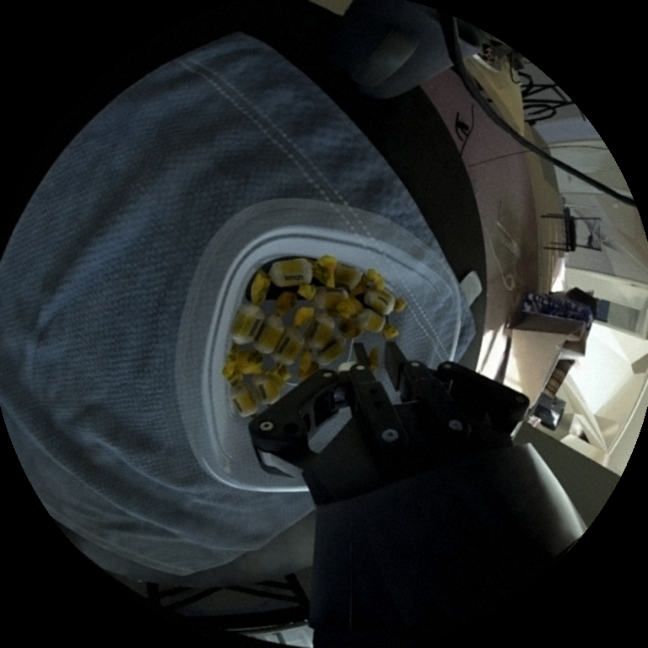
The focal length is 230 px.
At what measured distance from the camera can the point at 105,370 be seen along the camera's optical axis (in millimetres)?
109

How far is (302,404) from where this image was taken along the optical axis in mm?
96

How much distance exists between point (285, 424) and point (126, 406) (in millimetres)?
140

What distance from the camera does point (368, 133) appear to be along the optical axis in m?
0.140

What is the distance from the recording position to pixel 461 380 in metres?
0.105

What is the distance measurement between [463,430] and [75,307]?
226 millimetres

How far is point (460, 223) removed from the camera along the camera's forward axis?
0.197 meters

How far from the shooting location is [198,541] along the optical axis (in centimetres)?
15.1

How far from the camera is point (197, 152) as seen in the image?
0.319ft

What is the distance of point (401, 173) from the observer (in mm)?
159

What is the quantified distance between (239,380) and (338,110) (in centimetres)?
21.3

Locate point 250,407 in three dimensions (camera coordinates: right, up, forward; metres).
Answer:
(-0.049, -0.055, 0.142)

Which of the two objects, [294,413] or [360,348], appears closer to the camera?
[294,413]

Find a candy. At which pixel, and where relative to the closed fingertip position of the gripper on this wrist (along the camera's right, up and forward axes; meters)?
(325,271), offset (-0.036, 0.054, -0.034)

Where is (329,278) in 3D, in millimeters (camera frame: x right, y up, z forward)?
(3, 28, 141)

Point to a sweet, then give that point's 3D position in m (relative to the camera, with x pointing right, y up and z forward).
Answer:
[321, 321], at (-0.002, 0.001, 0.145)

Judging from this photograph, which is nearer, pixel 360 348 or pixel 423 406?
pixel 423 406

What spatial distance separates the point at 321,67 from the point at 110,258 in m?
0.221

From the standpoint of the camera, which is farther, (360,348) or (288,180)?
(360,348)
